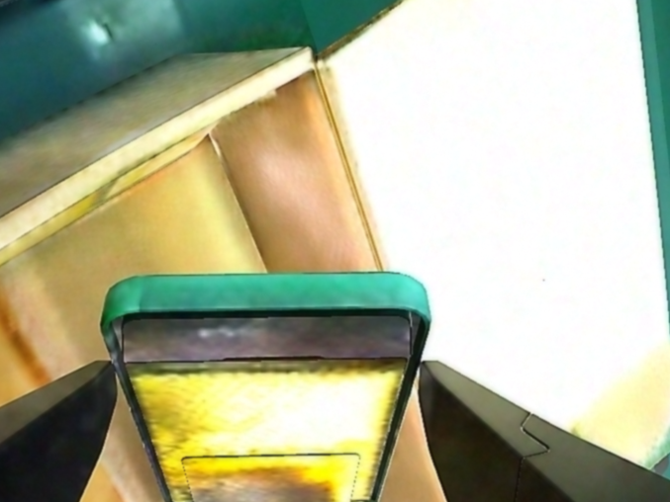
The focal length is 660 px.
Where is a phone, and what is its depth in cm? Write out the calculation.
Location: (256, 415)
Opposite edges: (132, 416), (404, 416)
Apparent size = 404 − 132 = 272 px
Real size ≈ 7.0 cm
Distance from the camera = focal length × real size ÷ apparent size = 660 × 7.0 ÷ 272 = 17.0 cm
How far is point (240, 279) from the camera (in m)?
0.137
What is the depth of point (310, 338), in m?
0.139
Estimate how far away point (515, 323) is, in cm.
26.3
